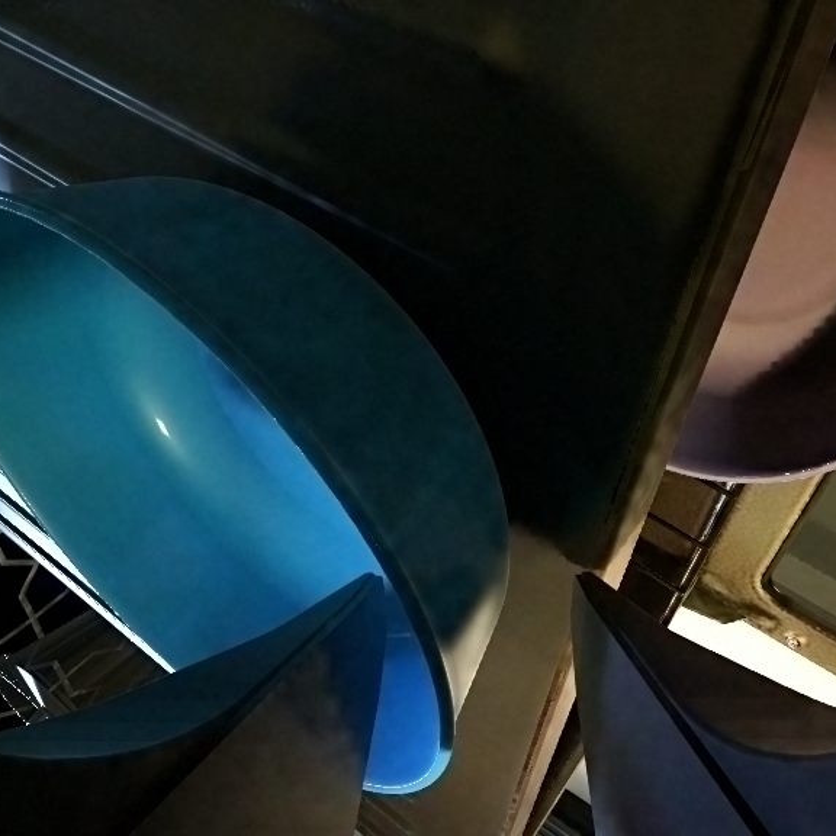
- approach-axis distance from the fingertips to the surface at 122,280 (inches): 2.3
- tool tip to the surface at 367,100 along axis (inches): 1.3
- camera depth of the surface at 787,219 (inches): 7.9
